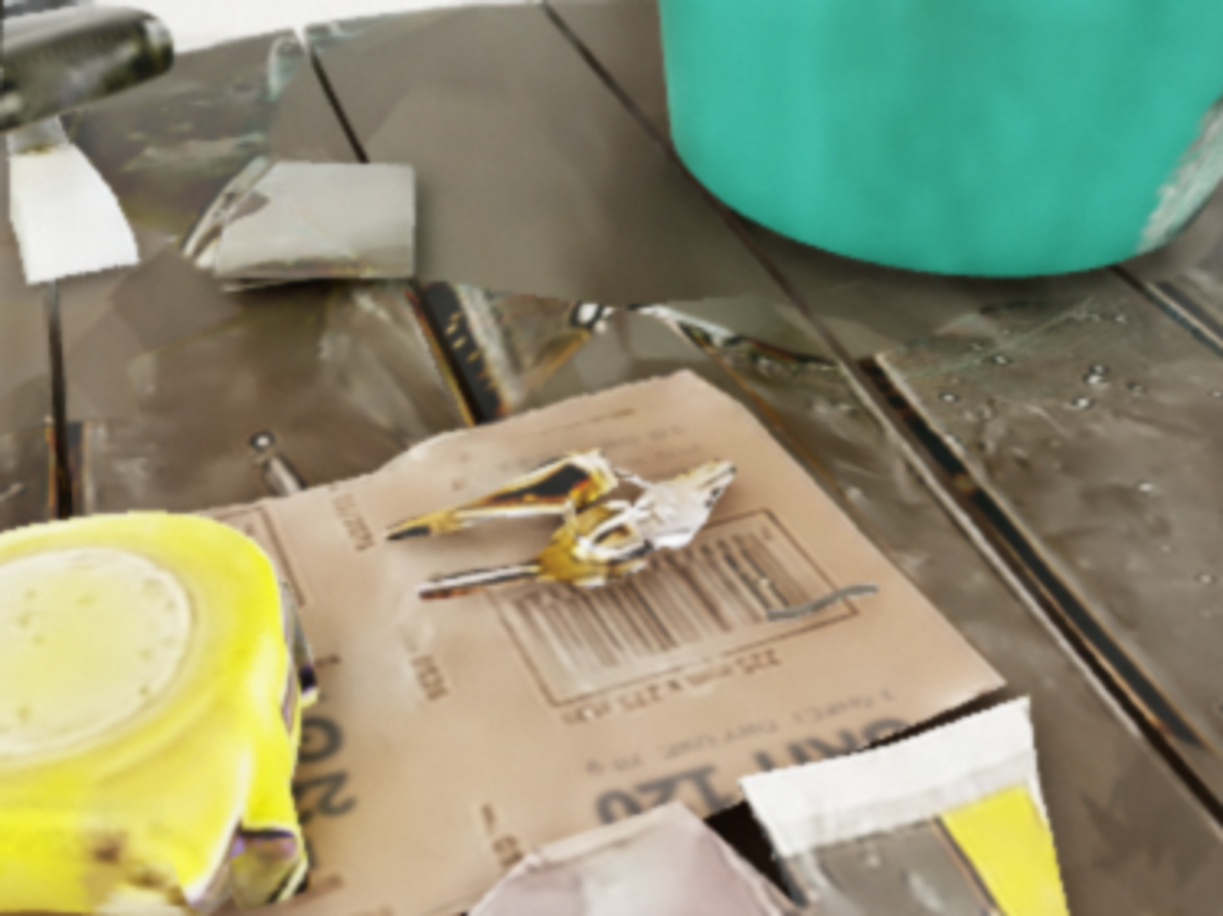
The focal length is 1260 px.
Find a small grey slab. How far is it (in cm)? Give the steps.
Position in the image: (344, 224)
Edge pixels: (225, 220), (412, 220)
Span in the image = 412 - 225 = 187 px
Real span: about 6.0 cm
Depth = focal length * real span / span in the image = 1260 * 6.0 / 187 = 40.4 cm
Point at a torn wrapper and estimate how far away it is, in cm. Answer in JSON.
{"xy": [943, 871], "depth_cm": 22.9}
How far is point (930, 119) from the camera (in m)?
0.357
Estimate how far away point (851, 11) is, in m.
0.344
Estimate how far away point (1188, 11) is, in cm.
33.2
